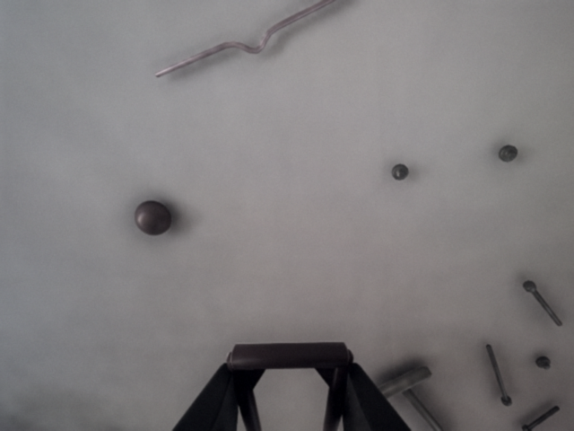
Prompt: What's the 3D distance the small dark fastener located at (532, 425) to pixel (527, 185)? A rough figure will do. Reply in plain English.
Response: Close to 9 cm.

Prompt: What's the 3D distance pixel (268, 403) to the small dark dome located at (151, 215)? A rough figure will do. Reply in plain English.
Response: Close to 8 cm.

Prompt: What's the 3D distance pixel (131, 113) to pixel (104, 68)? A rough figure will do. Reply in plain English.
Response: Close to 1 cm.

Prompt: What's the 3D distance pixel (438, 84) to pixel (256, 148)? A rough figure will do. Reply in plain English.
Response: Close to 5 cm.

